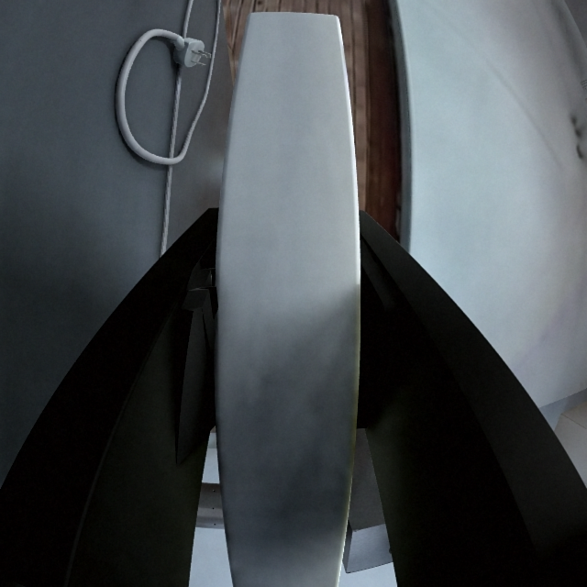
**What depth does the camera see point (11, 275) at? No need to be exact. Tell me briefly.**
Point (11, 275) appears at a camera distance of 4 inches.

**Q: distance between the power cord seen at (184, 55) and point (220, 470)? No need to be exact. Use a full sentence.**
The direct distance between the power cord seen at (184, 55) and point (220, 470) works out to 15 inches.

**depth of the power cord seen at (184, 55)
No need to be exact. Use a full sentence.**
The power cord seen at (184, 55) is at a depth of 9 inches.

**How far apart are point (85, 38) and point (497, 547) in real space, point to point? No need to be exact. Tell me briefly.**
Between point (85, 38) and point (497, 547), the distance is 9 inches.

